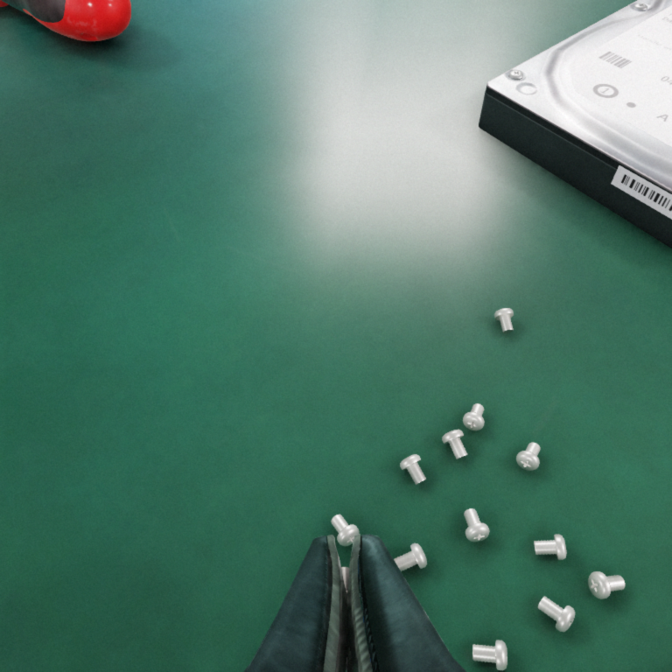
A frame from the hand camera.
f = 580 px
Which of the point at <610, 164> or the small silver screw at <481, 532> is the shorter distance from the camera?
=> The small silver screw at <481, 532>.
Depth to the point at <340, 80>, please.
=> Approximately 24.8 cm.
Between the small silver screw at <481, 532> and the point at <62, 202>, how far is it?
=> Approximately 18.0 cm.
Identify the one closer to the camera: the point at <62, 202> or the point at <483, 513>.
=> The point at <483, 513>.
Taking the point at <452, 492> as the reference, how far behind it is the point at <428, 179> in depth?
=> Approximately 6.8 cm.
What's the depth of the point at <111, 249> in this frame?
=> Approximately 19.3 cm.
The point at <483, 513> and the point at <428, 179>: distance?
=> Approximately 12.1 cm.
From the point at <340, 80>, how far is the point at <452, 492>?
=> Approximately 18.5 cm.
